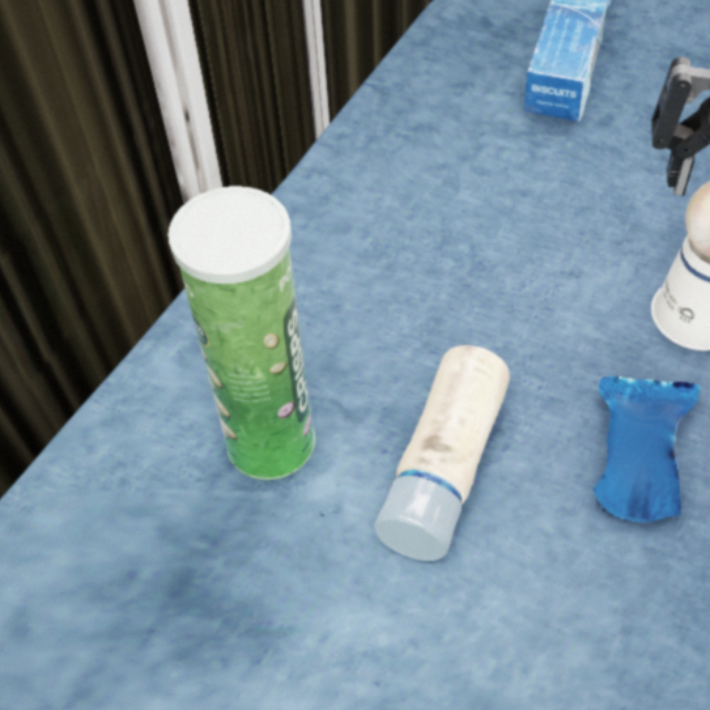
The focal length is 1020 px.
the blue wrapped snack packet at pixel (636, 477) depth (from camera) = 29in.
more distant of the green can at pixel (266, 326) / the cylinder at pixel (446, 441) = The cylinder.
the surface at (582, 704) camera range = 26in.
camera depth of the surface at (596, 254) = 35in.
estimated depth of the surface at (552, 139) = 38in.
